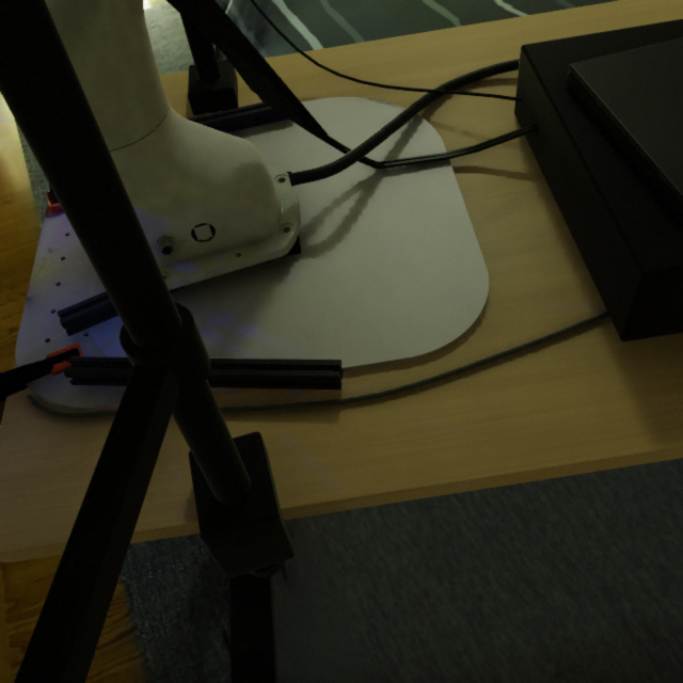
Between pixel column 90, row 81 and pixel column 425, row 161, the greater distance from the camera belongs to pixel column 425, row 161.
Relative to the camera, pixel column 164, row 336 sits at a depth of 38 cm.
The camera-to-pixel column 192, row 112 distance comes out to 91 cm.
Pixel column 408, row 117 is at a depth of 82 cm.
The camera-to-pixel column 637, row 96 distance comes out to 66 cm.
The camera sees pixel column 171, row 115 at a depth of 64 cm.
